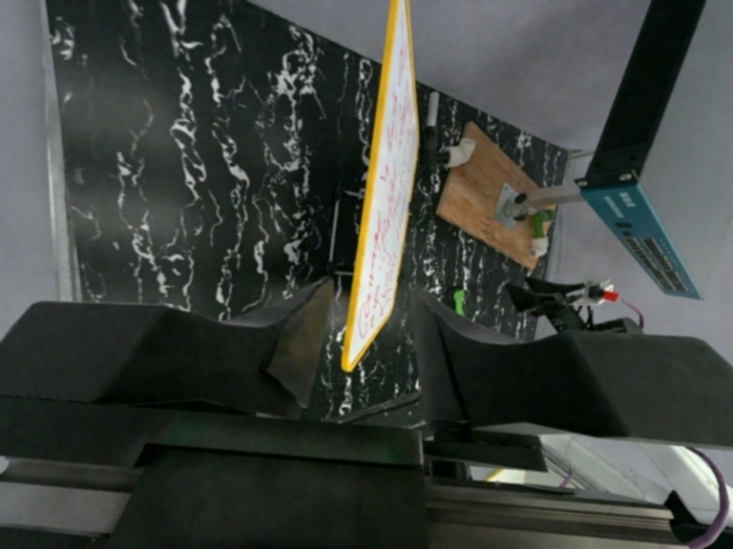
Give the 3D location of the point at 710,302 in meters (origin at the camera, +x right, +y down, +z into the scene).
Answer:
(0.776, 0.064, 0.496)

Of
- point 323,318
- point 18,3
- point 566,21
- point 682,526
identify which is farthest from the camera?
point 682,526

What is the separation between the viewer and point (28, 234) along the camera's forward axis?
26.4cm

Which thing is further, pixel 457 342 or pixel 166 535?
pixel 457 342

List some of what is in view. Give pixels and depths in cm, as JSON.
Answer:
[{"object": "wire easel stand", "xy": [341, 190], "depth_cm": 38.9}, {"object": "whiteboard", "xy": [371, 272], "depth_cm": 23.8}]

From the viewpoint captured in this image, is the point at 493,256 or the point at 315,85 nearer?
the point at 315,85

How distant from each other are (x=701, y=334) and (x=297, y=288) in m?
0.908

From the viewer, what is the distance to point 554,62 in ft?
1.273

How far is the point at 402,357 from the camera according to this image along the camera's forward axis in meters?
0.529

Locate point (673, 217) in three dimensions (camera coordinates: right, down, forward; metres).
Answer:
(0.377, -0.070, 0.270)

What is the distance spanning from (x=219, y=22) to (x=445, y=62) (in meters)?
0.355

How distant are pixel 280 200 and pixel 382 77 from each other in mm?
243

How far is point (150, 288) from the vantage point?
304 millimetres

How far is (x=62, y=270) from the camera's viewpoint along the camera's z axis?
28.9 cm

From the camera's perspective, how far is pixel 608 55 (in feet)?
1.219

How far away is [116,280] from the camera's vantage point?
28.8 centimetres

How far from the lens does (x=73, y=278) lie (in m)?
0.300

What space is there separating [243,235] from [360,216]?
0.668 ft
